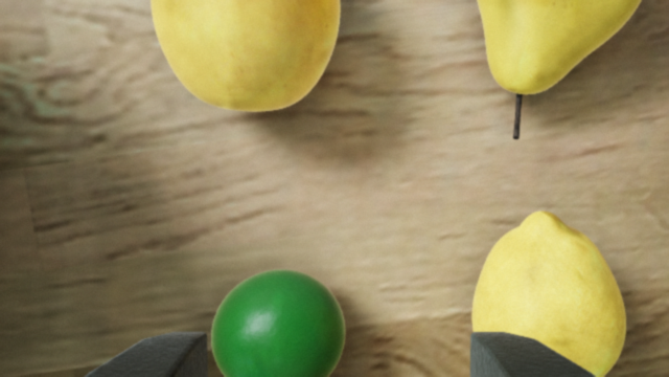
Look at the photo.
Of pixel (534, 292) and pixel (306, 145), which lies nearer to the camera?
Pixel (534, 292)
Can you tell if the green lime located at (260, 320) is closer to the camera than pixel (15, 157)? Write 1 for yes and 0 for no.
1
Could you estimate how far pixel (666, 185) is from the camera?
Approx. 31.2 cm
Tell me the distance between the green lime located at (260, 320) and pixel (666, 185).
Approx. 20.3 cm
